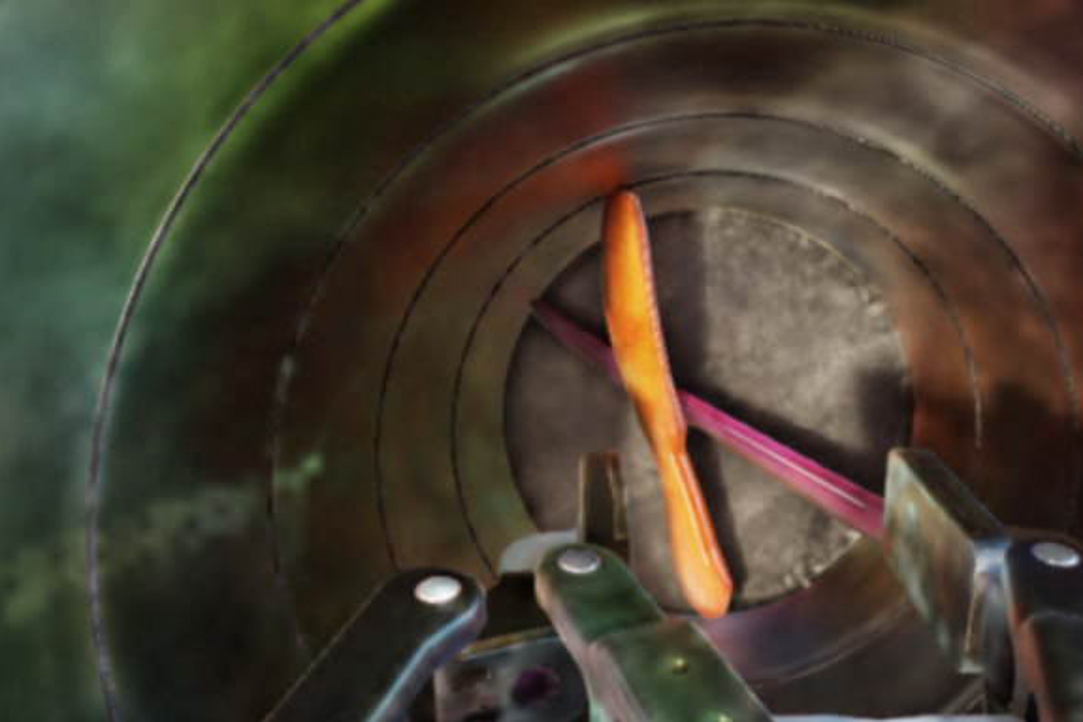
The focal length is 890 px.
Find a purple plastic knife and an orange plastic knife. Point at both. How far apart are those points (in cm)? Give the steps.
Purple plastic knife: at (793, 474), depth ≈ 31.8 cm
Orange plastic knife: at (628, 249), depth ≈ 31.6 cm
Gap across the image ≈ 9.9 cm
Depth gap = 31.8 - 31.6 = 0.2 cm
Straight-line distance = sqrt(gap across the image^2 + depth gap^2) = sqrt(9.9^2 + 0.2^2) = 9.9 cm
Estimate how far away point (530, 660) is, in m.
0.113
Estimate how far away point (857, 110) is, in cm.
23.8
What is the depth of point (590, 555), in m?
0.120
